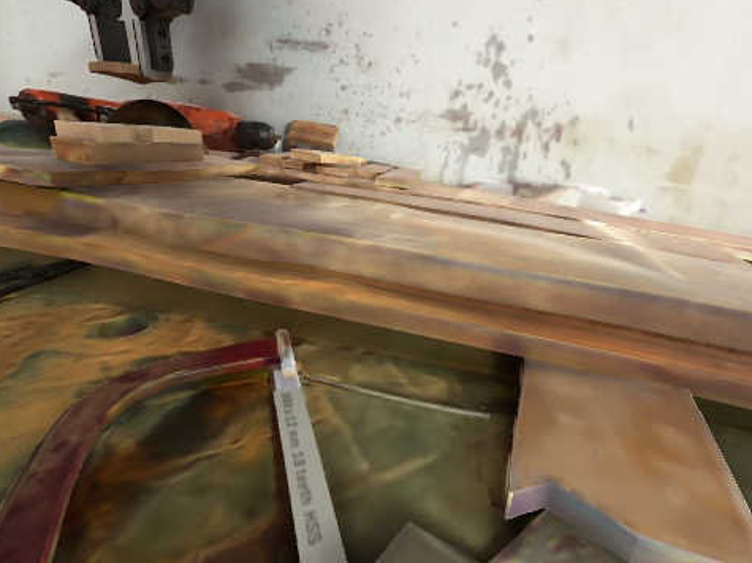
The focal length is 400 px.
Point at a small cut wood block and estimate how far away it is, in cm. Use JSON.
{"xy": [114, 70], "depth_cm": 28.2}
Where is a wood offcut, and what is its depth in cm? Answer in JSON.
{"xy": [326, 133], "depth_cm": 57.1}
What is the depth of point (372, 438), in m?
0.178
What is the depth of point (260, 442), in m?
0.172
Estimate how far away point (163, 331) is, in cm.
25.1
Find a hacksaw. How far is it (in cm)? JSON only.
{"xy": [53, 470], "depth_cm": 14.2}
